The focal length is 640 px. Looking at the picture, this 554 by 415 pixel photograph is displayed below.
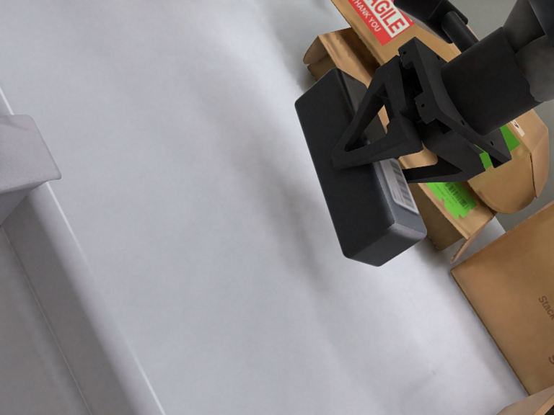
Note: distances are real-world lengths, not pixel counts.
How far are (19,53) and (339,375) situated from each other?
314 millimetres

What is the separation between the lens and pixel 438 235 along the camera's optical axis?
28.45 inches

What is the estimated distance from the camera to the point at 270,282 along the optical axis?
1.542 feet

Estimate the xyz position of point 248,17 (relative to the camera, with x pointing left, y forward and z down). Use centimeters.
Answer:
(3.2, 71.9, -21.5)

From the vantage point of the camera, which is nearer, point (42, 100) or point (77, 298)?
point (77, 298)

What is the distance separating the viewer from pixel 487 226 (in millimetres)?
903

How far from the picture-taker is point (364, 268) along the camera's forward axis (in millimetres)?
583

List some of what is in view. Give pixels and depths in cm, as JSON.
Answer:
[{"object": "black power bank", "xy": [366, 231], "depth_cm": 44.2}]

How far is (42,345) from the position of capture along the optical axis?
0.401m

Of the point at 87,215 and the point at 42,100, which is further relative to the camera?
the point at 42,100

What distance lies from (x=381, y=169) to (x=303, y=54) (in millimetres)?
359

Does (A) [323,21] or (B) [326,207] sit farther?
(A) [323,21]

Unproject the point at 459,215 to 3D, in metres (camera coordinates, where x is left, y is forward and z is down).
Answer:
(-0.188, 0.656, 0.009)

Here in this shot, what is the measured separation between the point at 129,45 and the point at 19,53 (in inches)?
4.47

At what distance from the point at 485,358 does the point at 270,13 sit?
0.467m

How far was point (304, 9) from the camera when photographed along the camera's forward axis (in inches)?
34.42

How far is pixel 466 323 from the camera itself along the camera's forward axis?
0.671 m

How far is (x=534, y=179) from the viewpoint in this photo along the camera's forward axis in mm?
667
